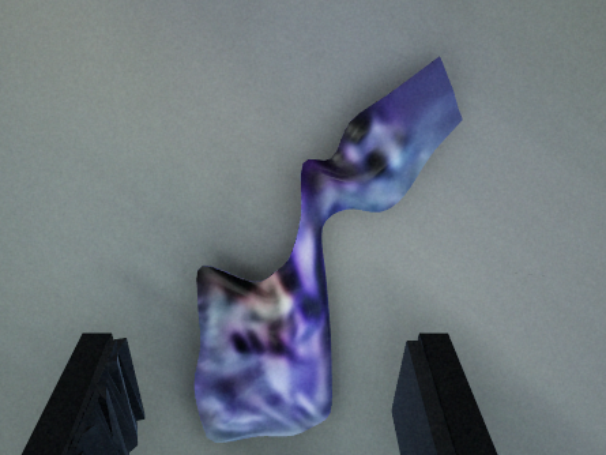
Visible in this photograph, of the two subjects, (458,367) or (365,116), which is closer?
(458,367)

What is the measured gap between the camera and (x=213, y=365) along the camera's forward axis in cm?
13.5

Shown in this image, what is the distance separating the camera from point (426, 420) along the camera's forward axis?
91 millimetres

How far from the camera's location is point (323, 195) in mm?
133

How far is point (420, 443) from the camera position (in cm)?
9.6

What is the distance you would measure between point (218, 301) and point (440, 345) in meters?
0.06

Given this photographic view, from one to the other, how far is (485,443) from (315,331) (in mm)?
59

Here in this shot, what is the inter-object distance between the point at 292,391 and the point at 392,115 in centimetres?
8.3

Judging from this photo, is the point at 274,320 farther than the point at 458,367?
Yes

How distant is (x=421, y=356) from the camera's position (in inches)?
4.05

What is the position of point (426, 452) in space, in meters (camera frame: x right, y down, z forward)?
(0.024, 0.043, 0.091)

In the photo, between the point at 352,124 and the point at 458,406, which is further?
the point at 352,124

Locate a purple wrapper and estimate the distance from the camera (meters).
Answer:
(253, 373), 0.134 meters

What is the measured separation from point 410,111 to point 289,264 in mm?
52

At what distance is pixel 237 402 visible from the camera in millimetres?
138

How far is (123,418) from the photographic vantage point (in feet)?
0.34

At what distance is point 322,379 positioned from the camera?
13.9 cm

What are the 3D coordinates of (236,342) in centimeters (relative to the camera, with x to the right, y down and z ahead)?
(-1.8, 3.2, 13.0)
